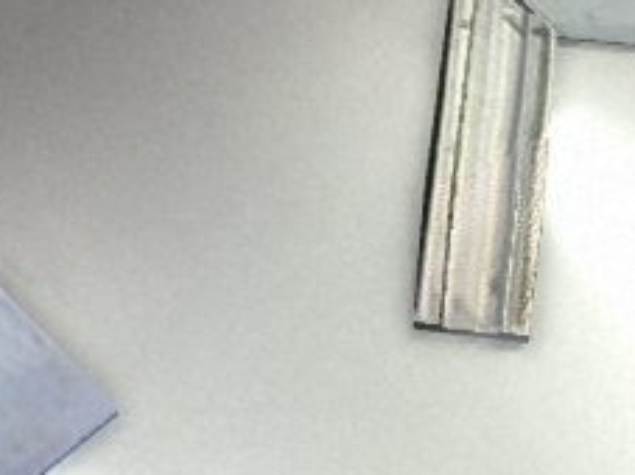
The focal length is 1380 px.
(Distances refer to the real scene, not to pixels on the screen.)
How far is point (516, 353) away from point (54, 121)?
185 mm

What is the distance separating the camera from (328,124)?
0.492 meters

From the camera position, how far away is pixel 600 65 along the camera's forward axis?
19.49 inches

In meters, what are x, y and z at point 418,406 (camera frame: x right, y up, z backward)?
(0.032, -0.054, -0.437)

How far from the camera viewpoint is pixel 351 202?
0.476 metres

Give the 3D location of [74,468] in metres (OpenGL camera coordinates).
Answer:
(-0.075, -0.072, -0.437)

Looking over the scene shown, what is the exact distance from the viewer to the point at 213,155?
1.606 feet

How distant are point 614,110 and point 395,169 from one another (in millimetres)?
81

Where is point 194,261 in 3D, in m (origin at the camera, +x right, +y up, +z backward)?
(-0.041, -0.008, -0.470)

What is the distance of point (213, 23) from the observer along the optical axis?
518 mm

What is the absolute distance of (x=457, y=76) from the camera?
1.607ft

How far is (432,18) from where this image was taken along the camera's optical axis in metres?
0.511

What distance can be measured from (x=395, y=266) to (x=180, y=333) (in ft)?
0.244

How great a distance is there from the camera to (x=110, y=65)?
51.2 centimetres

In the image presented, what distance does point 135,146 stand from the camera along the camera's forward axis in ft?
1.621
